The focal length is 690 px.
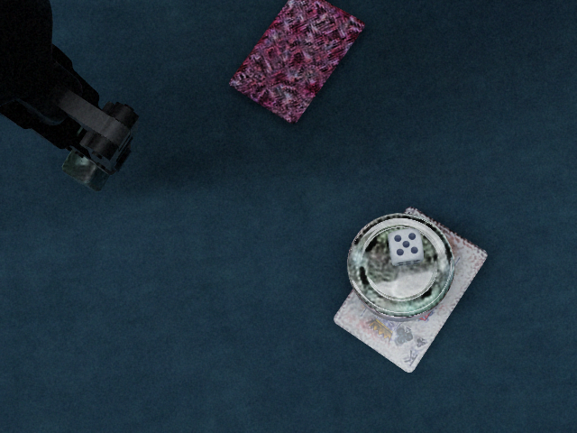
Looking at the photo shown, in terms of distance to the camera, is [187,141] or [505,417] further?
[187,141]

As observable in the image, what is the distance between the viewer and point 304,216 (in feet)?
1.43

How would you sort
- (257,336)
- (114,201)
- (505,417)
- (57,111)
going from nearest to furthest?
(57,111)
(505,417)
(257,336)
(114,201)

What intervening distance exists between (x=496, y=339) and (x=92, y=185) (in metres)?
0.26

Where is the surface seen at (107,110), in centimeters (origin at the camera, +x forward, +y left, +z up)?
(31.5, 8.3, 4.9)

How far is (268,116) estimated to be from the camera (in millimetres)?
458

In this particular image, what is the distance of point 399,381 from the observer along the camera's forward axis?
40.4 cm

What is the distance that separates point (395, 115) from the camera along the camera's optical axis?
446 millimetres

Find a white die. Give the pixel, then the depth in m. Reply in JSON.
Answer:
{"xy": [410, 241], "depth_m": 0.369}

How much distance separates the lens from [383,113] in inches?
17.61

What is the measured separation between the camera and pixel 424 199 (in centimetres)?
42.9

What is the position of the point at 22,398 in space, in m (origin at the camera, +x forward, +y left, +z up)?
(0.432, 0.168, -0.114)

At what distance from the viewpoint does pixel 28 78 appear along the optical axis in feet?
0.91

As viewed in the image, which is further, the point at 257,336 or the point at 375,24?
the point at 375,24

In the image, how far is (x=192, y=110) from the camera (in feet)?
1.53

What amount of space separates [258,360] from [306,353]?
30 mm

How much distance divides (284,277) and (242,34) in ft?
0.57

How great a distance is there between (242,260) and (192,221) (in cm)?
4.3
